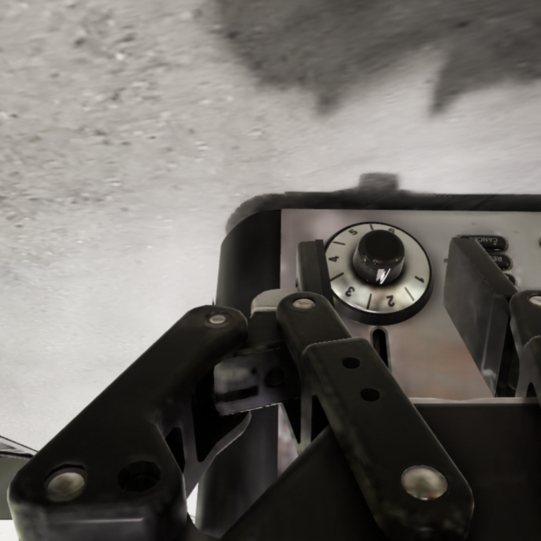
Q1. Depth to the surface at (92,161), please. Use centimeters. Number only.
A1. 26.7

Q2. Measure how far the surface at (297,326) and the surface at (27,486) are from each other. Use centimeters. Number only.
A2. 5.6

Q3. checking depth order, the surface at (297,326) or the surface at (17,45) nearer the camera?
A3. surface at (297,326)

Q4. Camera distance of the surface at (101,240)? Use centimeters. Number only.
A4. 32.4

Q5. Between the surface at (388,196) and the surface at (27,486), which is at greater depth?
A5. surface at (388,196)

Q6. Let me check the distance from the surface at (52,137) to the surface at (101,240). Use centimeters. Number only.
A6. 8.1

